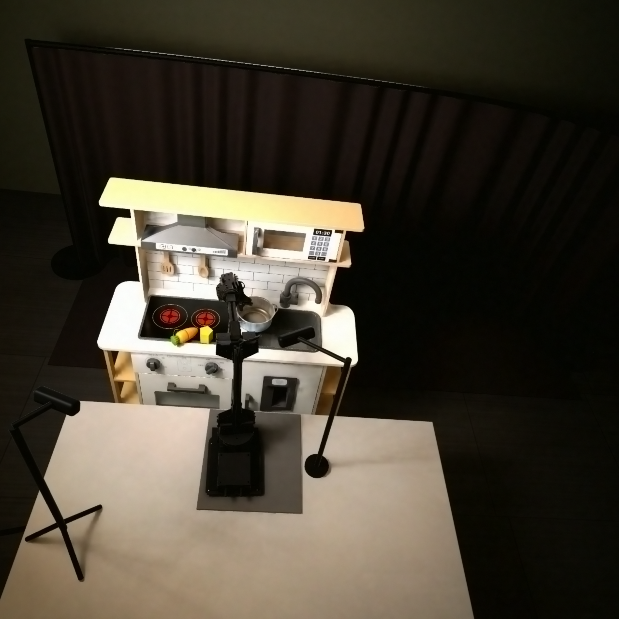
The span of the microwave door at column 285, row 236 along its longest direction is 0.27 metres.
